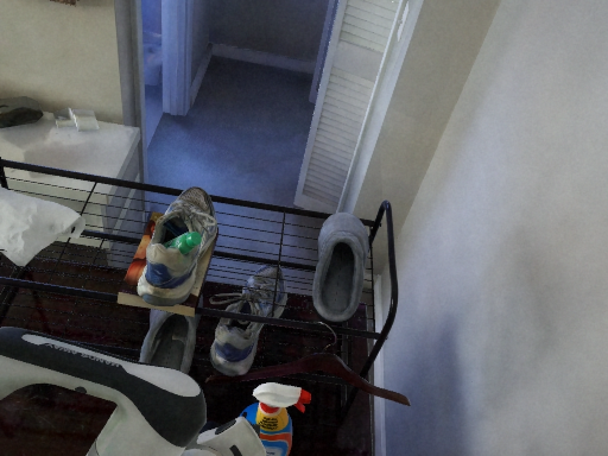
Based on this photo, what's the distance between the black shoe rack at pixel x=244, y=317 and the white tissue at pixel x=35, y=227? 418 millimeters
The grey slipper at pixel x=341, y=240 less wide than 38 millimeters? Yes or no? No
Along the viewing direction, how far away is the black shoe rack at pixel x=244, y=317? 983 millimeters
